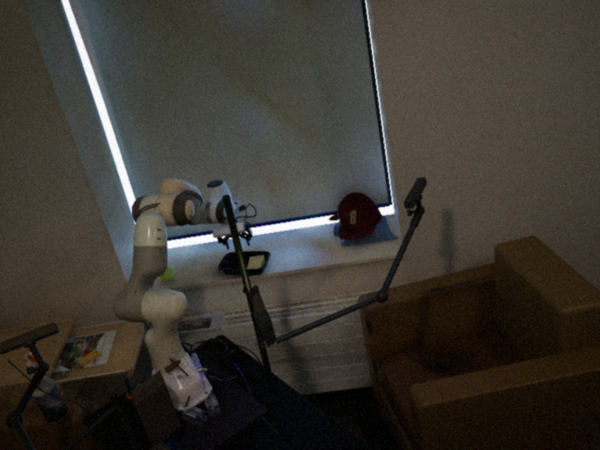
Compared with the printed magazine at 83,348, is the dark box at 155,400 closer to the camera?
yep
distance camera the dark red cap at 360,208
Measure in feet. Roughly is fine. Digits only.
10
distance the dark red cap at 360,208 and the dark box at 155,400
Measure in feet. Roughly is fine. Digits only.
4
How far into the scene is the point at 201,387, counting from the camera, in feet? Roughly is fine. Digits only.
7
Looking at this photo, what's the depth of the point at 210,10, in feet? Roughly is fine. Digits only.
9
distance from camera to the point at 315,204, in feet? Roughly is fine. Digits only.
10
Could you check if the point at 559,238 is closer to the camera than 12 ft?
yep
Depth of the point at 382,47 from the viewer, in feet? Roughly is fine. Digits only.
8
